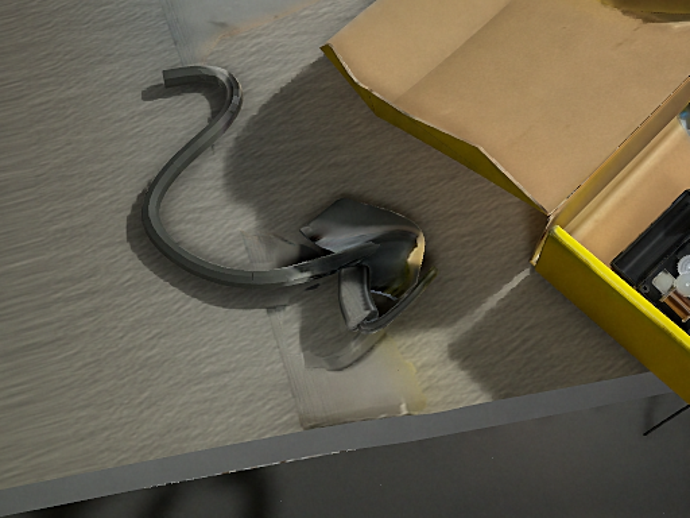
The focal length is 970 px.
Comparing the dark grey corded gadget at (379, 278) and point (630, 513), the smaller distance from the camera belongs to the dark grey corded gadget at (379, 278).
The distance from the camera to point (128, 203) is 54cm.
Relative to the camera, point (563, 18) sits at a depth of 55cm.
The direct distance between point (640, 122) and the dark grey corded gadget at (379, 278) works out to 16cm.
